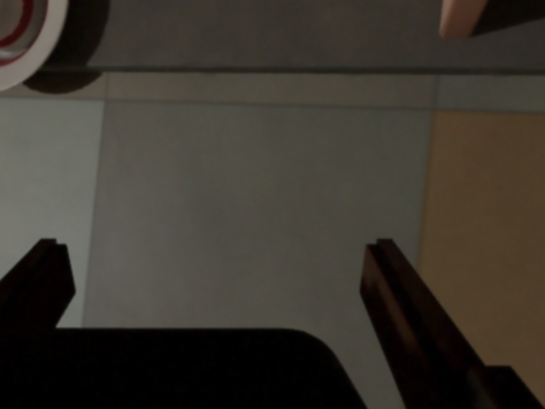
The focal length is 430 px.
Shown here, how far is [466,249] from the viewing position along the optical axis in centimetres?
35.0

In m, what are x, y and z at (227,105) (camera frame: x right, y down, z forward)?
(-0.042, -0.092, 0.399)

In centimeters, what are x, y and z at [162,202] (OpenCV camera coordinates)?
(-10.6, -0.2, 41.1)

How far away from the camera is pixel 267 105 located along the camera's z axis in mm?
390

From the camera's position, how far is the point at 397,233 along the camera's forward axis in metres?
0.362

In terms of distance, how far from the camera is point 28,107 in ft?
1.480

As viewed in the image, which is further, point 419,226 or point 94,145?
point 94,145

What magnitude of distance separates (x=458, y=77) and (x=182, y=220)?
264 mm

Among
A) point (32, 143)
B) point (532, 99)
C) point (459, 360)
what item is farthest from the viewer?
point (32, 143)

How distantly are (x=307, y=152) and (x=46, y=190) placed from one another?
0.905 feet

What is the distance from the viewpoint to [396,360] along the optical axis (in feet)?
0.288

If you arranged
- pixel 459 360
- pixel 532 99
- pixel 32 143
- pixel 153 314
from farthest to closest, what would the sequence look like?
pixel 32 143, pixel 153 314, pixel 532 99, pixel 459 360

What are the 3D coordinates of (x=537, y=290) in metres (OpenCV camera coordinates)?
(0.197, 0.064, 0.338)

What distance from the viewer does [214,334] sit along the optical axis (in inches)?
0.77

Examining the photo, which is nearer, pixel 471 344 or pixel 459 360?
pixel 459 360

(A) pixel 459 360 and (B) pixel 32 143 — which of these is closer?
(A) pixel 459 360

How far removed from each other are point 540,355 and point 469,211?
117 mm

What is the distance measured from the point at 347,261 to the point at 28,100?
0.371 m

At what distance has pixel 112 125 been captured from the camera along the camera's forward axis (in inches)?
16.79

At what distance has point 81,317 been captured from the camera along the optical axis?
1.401 feet

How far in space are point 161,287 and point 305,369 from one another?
1.336ft

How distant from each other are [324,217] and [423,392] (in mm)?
302

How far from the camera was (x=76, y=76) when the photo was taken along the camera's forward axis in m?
0.438
